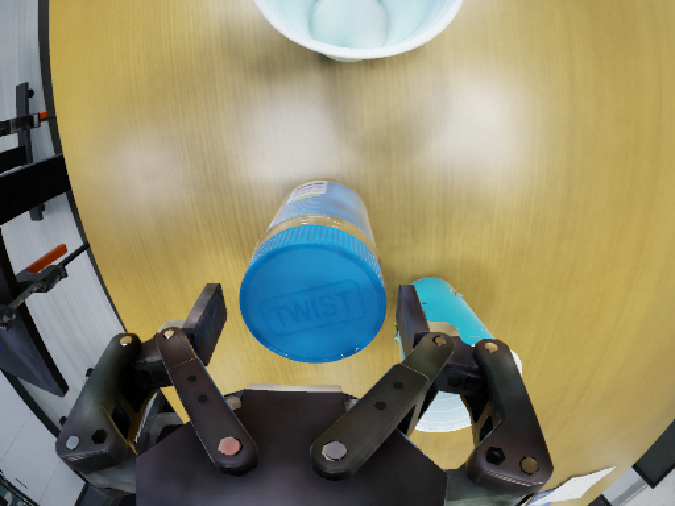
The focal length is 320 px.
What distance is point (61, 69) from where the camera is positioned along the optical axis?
192 mm

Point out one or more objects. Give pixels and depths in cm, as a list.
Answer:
- folded paper [574,485]: 61.8 cm

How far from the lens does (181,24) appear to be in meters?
0.190

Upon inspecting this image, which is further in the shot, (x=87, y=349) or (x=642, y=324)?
(x=87, y=349)

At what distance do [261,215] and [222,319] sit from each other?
13.6 centimetres

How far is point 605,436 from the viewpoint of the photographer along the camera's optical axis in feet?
1.640

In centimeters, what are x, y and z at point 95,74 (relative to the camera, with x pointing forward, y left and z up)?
(20.1, 22.7, 16.8)

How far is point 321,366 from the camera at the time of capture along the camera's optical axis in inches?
13.39

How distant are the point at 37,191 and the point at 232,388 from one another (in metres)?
0.449

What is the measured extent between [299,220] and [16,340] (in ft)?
1.606

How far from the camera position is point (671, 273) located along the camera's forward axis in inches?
11.54

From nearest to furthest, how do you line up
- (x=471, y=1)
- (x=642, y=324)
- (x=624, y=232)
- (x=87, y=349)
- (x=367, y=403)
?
1. (x=367, y=403)
2. (x=471, y=1)
3. (x=624, y=232)
4. (x=642, y=324)
5. (x=87, y=349)

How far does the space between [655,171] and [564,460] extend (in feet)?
2.329

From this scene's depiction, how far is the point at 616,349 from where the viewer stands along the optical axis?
13.86 inches

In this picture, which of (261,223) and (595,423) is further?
(595,423)

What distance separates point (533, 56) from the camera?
19.8cm

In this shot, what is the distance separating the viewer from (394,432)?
0.075 m

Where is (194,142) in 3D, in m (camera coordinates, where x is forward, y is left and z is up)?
(0.236, 0.120, 0.093)
